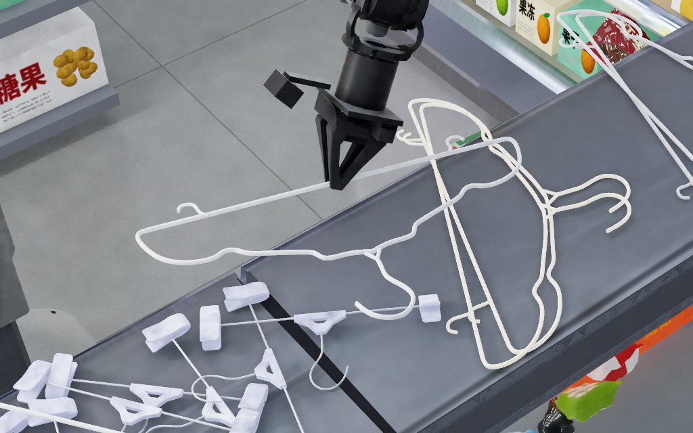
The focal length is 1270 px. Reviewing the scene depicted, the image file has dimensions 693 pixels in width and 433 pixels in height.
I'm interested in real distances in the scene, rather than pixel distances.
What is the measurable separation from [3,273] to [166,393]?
1.829 feet

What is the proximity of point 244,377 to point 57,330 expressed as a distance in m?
1.131

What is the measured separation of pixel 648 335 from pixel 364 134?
0.781m

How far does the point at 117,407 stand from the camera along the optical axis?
1329 mm

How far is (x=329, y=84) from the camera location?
134.4 centimetres

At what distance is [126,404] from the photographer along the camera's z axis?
4.366ft

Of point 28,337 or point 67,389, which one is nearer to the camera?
point 67,389

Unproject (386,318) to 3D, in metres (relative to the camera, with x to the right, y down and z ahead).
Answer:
(0.039, 0.100, 1.232)

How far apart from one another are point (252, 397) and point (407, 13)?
0.434m

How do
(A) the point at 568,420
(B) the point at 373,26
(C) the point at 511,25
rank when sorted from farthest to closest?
(C) the point at 511,25 → (A) the point at 568,420 → (B) the point at 373,26

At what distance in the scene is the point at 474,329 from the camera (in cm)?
139.6

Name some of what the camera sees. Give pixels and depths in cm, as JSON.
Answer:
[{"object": "white clip hanger", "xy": [63, 362], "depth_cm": 137.4}]

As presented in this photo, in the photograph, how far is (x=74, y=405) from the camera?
4.426ft

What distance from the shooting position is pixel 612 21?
2823 millimetres

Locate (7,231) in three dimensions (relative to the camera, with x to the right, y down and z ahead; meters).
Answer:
(-0.475, 0.021, 1.771)

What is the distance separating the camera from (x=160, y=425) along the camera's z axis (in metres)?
1.309

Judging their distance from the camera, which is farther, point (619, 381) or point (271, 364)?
point (619, 381)

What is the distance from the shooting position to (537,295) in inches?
56.16
